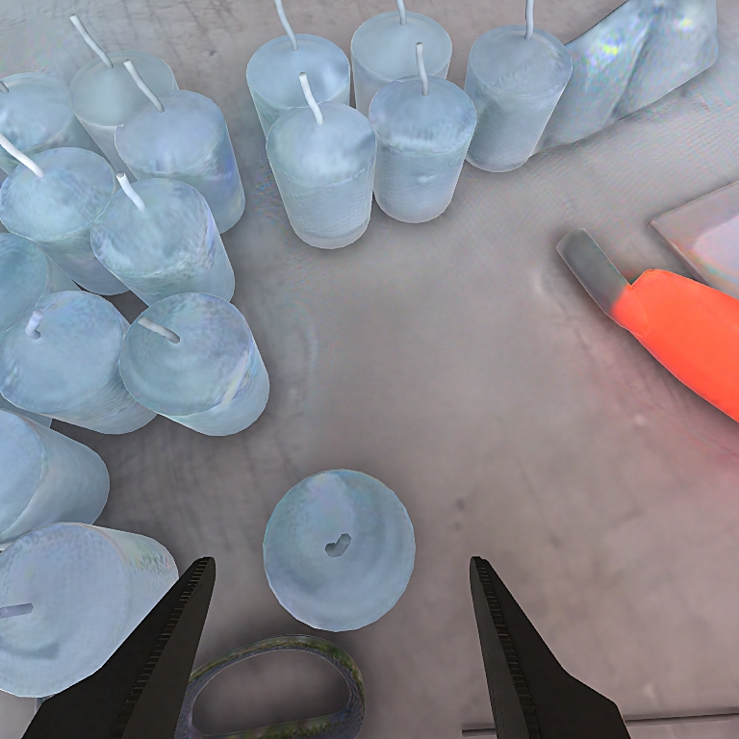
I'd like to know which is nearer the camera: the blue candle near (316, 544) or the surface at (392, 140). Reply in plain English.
I'd say the blue candle near (316, 544).
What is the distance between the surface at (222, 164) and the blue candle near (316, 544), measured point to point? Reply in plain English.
The distance is about 133 mm.
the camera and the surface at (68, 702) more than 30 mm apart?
Yes.
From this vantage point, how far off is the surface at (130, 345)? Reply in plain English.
Roughly 139 mm from the viewpoint.
